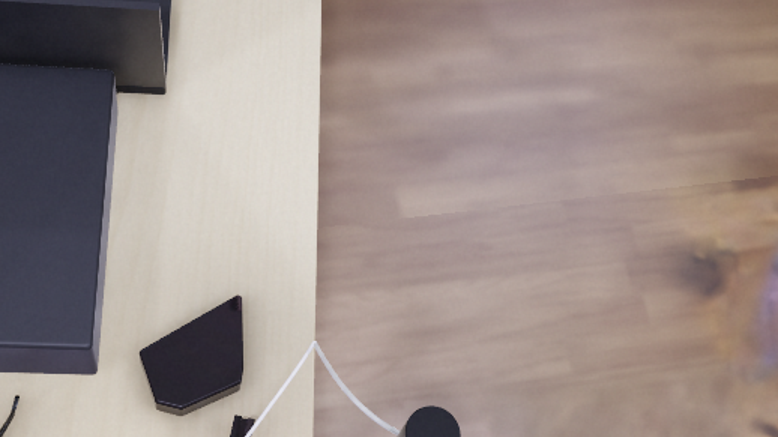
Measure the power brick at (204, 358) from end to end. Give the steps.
Actual span ≈ 10.3 cm
Edges: (148, 387), (243, 340)
Apparent span = √((243 - 148)² + (387 - 340)²) = 106 px
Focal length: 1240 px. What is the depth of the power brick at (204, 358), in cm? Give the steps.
Distance = focal length × actual span / apparent span = 1240 × 10.3 / 106 = 120.5 cm
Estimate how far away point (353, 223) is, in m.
2.157
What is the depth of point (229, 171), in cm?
133.7
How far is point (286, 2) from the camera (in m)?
1.430
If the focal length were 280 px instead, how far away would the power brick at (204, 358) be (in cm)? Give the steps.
Distance = focal length × actual span / apparent span = 280 × 10.3 / 106 = 27.2 cm
